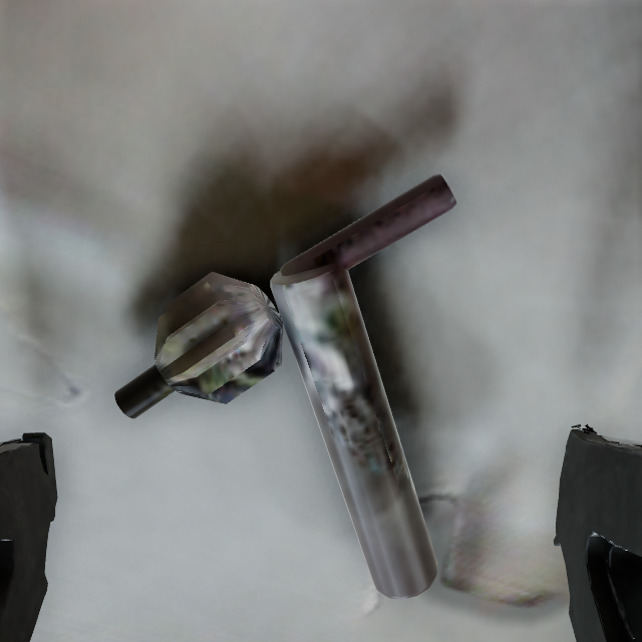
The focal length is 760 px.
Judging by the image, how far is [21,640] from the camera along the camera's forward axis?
0.272ft

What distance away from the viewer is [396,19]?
8.2 centimetres

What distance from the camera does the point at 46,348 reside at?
3.72 inches

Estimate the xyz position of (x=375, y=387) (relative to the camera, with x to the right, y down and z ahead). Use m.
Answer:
(0.006, 0.008, 0.088)

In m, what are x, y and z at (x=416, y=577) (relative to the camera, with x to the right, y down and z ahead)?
(0.012, 0.032, 0.096)

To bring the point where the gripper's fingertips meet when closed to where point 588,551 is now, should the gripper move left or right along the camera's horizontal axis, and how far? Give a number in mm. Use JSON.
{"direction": "right", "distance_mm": 31}

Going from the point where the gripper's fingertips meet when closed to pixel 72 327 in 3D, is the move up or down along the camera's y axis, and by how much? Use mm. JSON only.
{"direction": "up", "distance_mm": 19}

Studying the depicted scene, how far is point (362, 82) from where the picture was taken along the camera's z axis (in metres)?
0.08

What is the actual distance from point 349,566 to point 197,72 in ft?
0.22

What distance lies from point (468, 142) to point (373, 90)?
0.041 ft

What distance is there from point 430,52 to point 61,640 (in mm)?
95

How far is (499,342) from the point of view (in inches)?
3.75

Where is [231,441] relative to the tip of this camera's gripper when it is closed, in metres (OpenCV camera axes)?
(-0.010, -0.004, 0.007)

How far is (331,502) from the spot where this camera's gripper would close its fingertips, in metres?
0.01

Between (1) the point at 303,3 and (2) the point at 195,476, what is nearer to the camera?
(1) the point at 303,3

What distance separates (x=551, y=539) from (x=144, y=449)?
0.187ft

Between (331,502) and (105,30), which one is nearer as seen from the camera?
(105,30)

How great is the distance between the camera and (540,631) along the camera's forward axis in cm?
11.2

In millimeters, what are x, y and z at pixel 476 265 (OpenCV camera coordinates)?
(19, -7, 92)

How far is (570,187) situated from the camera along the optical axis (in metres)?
0.09

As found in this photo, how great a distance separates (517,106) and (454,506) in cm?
5.3

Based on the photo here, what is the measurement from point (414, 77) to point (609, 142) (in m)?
0.02

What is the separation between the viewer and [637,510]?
69 millimetres

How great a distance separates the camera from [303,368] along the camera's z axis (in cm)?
8.7
